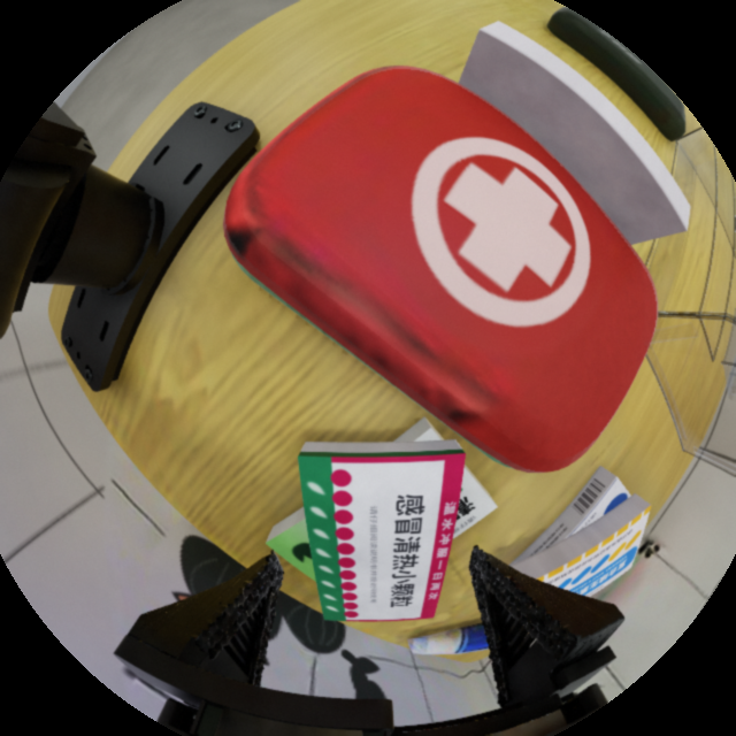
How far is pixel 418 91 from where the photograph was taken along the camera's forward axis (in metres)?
0.077

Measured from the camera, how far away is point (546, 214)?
85mm

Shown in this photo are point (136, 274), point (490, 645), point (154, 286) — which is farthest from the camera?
point (154, 286)

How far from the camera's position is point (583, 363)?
0.093m

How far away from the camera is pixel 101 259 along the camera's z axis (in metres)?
0.085

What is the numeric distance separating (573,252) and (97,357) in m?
0.266

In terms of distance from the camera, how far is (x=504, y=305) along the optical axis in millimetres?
90

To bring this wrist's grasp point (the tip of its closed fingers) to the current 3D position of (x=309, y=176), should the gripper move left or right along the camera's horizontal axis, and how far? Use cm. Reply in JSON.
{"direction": "left", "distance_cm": 2.5}

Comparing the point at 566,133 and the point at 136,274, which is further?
the point at 136,274

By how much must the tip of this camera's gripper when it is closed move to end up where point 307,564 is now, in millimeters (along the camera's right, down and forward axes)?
(-42, 30, 36)

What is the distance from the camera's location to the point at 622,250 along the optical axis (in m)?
0.086

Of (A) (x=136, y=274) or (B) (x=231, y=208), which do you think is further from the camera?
(A) (x=136, y=274)

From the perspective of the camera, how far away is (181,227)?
0.395ft

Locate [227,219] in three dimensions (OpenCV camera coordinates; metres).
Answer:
(-0.056, -0.059, 0.092)

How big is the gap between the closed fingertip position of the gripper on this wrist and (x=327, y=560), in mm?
32

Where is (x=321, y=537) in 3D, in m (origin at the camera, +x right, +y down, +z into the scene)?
(-0.023, 0.084, 0.122)

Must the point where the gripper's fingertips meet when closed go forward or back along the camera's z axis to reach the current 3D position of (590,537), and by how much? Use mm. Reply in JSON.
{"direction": "forward", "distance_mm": 19}

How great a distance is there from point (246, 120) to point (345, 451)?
0.187 meters

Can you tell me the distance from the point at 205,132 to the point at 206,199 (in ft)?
0.154

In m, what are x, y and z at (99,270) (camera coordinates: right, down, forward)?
(-0.132, -0.048, 0.089)

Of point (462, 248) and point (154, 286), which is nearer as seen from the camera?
point (462, 248)

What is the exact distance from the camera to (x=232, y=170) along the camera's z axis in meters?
0.124

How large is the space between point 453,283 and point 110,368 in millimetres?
203

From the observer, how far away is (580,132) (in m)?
0.065

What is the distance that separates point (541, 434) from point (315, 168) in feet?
0.436

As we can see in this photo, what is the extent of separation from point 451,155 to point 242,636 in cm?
19.7

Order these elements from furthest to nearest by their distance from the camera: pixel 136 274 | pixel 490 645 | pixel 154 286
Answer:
pixel 154 286
pixel 136 274
pixel 490 645
